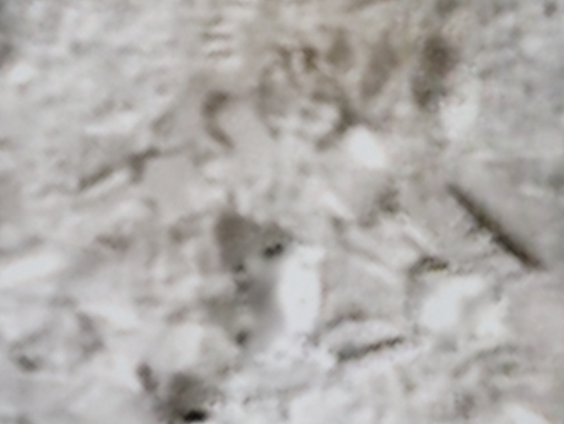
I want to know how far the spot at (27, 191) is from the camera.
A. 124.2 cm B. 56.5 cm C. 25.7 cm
C.

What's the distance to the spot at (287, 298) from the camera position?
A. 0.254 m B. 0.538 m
A.

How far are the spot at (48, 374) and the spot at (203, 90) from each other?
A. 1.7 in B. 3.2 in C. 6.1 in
B.

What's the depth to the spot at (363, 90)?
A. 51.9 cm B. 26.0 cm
B.

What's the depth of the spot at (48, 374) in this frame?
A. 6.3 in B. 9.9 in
B.

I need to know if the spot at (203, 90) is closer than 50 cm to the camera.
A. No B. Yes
B.

